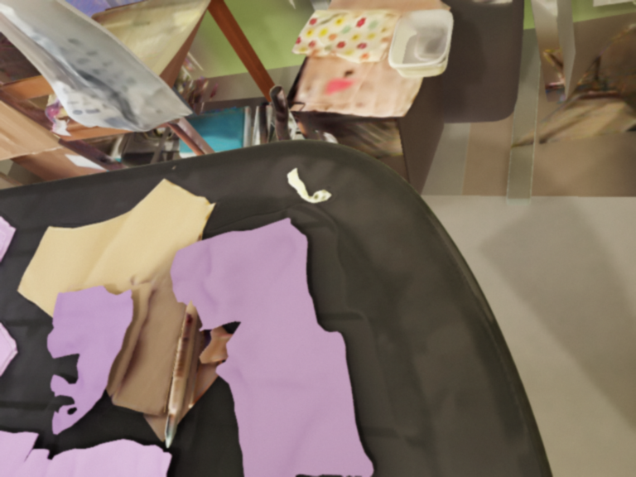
Along the camera's viewing axis, point (x=12, y=339) is 53 cm out.
Given the flat purple fabric @ (x=272, y=404) and the ragged purple scrap @ (x=98, y=337), the farther one from the lens is the ragged purple scrap.
Going straight from the pen @ (x=175, y=407) to point (x=61, y=413) covers 13 cm.
As far as I can tell, the pen @ (x=175, y=407) is 40 cm from the camera.
